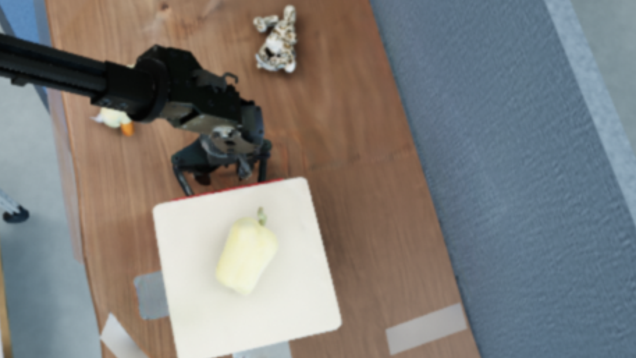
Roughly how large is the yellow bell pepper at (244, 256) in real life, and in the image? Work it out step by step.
Physical size ≈ 7.1 cm
Opposite edges: (230, 286), (265, 216)
Apparent size = √((265 − 230)² + (286 − 216)²) = 78 px
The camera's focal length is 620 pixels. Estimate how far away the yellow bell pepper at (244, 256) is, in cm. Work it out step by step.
Depth = focal length × physical size / apparent size = 620 × 7.1 / 78 = 56.4 cm
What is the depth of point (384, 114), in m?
0.745
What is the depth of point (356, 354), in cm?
66.0
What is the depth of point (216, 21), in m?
0.763
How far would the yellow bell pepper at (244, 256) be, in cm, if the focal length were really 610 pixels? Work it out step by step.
Depth = focal length × physical size / apparent size = 610 × 7.1 / 78 = 55.5 cm
